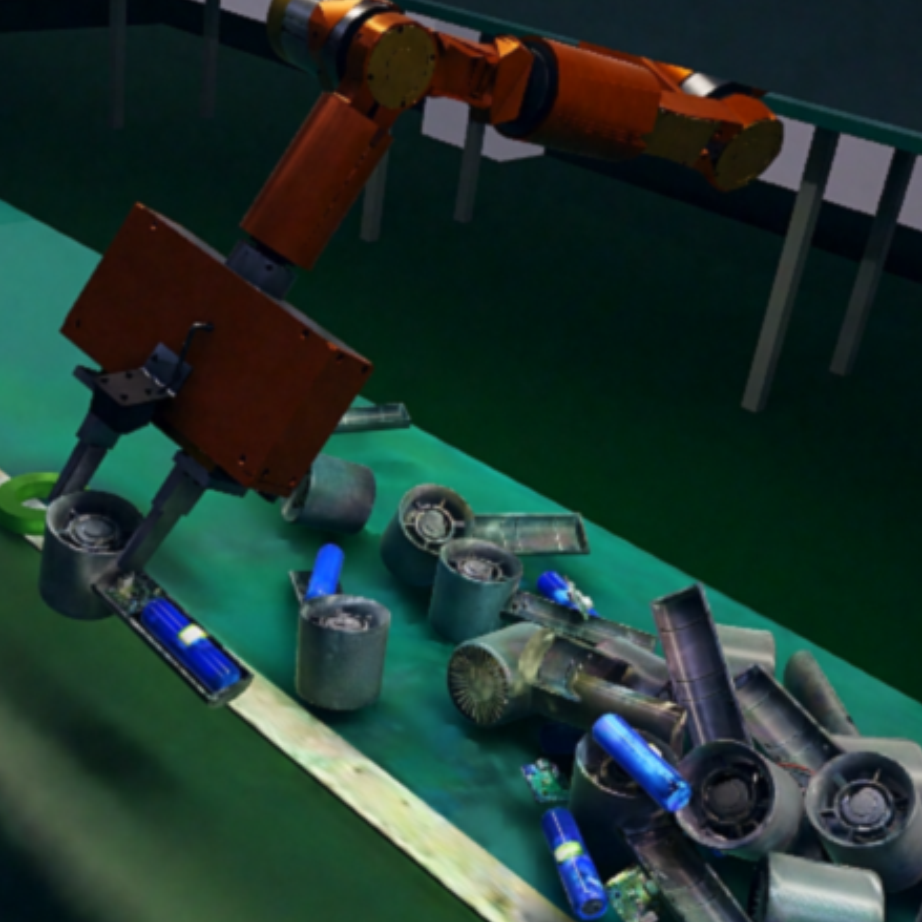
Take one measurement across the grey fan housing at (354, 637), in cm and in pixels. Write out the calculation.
True size: about 5.2 cm
Edge pixels: (298, 642), (388, 635)
Apparent size = sqrt((388 - 298)^2 + (642 - 635)^2) = 90 px
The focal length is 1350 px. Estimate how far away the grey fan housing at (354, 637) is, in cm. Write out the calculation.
Depth = focal length * true size / apparent size = 1350 * 5.2 / 90 = 78.0 cm
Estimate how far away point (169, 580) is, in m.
0.902
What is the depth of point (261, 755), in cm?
76.0
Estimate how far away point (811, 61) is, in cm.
44.4
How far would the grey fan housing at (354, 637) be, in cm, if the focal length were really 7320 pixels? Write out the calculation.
Depth = focal length * true size / apparent size = 7320 * 5.2 / 90 = 422.9 cm
